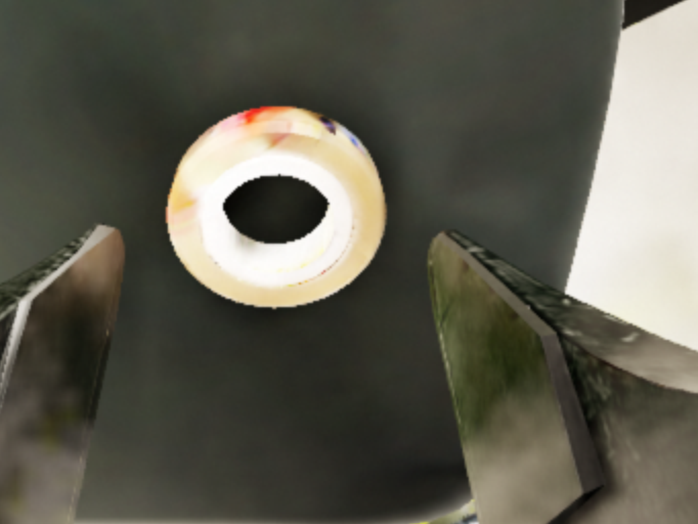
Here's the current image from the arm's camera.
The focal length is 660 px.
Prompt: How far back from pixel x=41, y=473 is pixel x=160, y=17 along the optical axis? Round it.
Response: 3 centimeters

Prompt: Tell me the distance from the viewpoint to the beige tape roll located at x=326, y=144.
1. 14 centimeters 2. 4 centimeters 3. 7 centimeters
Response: 1

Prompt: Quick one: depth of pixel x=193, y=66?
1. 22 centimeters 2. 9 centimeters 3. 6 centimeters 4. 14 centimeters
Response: 4

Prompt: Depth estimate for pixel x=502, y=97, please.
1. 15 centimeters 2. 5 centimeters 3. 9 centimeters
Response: 1

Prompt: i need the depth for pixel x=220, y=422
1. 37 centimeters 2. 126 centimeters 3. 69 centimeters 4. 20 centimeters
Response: 4

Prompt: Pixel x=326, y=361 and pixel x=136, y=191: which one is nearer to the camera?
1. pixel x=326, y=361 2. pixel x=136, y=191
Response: 2

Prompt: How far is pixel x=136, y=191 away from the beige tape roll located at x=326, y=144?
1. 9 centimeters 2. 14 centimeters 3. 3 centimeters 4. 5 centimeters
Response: 4

